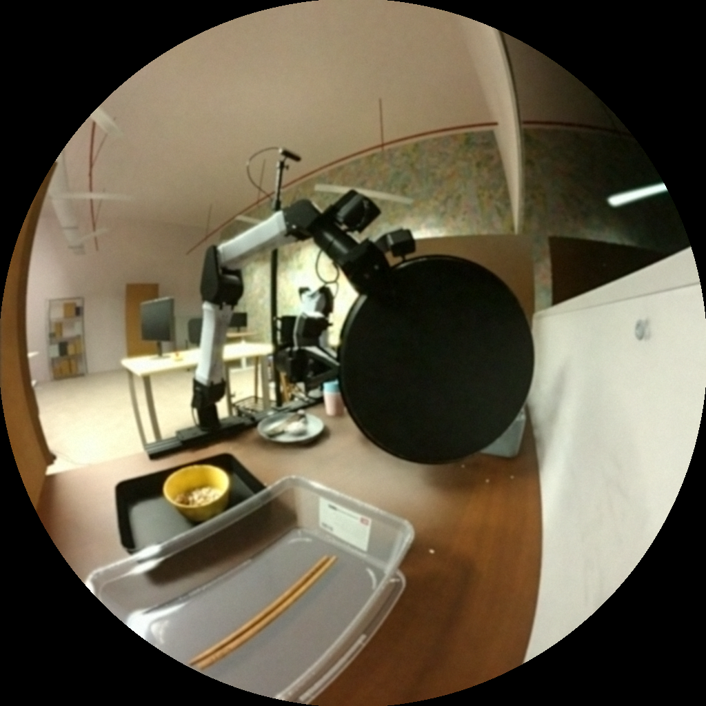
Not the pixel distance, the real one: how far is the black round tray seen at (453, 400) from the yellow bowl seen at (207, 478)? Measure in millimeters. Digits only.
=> 462
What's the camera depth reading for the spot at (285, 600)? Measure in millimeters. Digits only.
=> 169
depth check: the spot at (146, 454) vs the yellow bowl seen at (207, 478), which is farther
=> spot at (146, 454)
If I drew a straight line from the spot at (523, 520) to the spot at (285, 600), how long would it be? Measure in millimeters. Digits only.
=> 384
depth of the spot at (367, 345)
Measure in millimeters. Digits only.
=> 367
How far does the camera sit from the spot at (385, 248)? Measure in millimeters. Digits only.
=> 392
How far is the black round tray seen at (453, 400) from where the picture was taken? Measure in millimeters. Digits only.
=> 361
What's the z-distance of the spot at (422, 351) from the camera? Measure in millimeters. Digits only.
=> 362
